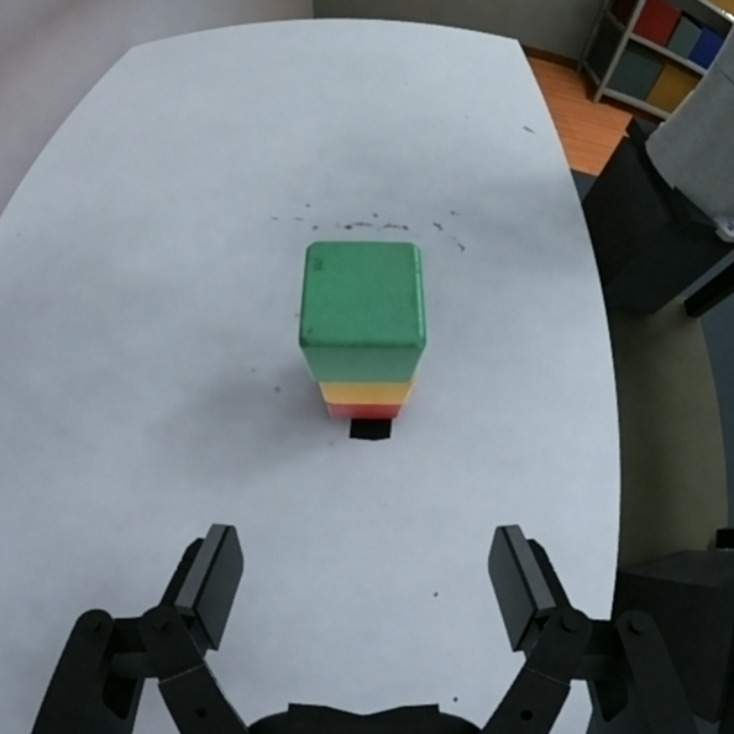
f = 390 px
<question>Could you work out the distance between the green block at column 350, row 292 and the point at column 478, row 654? Roughly is fine.</question>
<answer>approx 26 cm</answer>
<question>Q: distance between the point at column 313, row 27 and the point at column 461, row 84? Roughly is fine.</question>
<answer>Straight line: 31 cm.</answer>
<question>As seen in the photo, which lies farther from the camera: the green block at column 350, row 292 or the point at column 480, row 98?</question>
<answer>The point at column 480, row 98 is further away.</answer>
<question>What distance separates the point at column 313, row 27 from the camera? Roughly is fine.</question>
<answer>50 cm from the camera.</answer>
<question>Is it the point at column 478, row 654 or the point at column 461, row 84 that's closer to the camera?</question>
<answer>The point at column 478, row 654 is the nearer one.</answer>
<question>Is the point at column 398, row 697 more in the foreground than the point at column 25, row 223? Write 1 for yes and 0 for no.</question>
<answer>1</answer>
<question>camera to the point at column 308, row 121 distance pls
Roughly is fine.</question>
<answer>It's roughly 39 cm from the lens.</answer>
